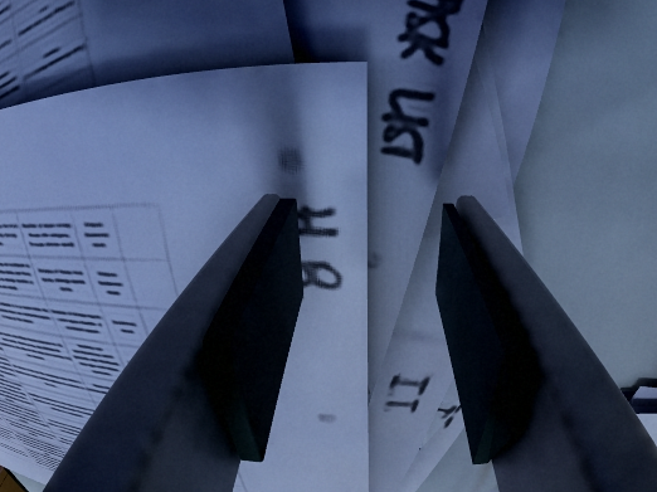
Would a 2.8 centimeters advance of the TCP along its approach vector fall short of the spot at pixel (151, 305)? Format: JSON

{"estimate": false}

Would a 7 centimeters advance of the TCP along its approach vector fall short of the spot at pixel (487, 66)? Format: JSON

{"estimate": false}

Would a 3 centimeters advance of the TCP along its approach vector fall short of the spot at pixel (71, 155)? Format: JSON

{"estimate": false}

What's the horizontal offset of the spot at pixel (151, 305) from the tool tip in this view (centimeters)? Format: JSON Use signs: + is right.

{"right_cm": -6.2}

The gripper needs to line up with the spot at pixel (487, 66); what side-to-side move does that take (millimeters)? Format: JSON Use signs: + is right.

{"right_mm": 32}

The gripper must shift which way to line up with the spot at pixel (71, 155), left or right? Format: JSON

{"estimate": "left"}

